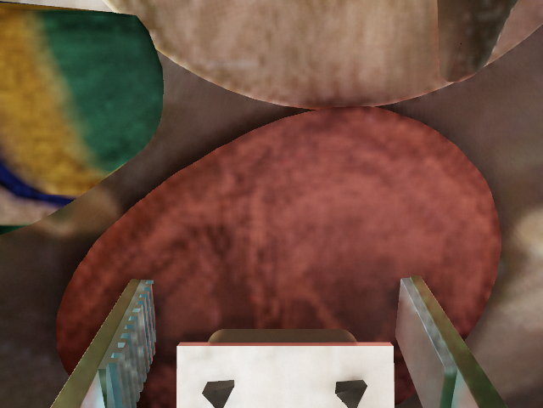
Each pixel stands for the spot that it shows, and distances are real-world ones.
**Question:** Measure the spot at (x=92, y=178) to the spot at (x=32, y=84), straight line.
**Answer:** 0.028 m

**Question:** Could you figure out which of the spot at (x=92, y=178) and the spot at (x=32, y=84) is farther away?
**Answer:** The spot at (x=92, y=178)

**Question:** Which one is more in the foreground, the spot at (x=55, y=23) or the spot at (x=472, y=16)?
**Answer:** The spot at (x=55, y=23)

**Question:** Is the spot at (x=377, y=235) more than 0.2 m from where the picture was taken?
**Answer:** No

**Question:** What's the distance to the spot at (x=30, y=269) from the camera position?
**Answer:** 0.186 m

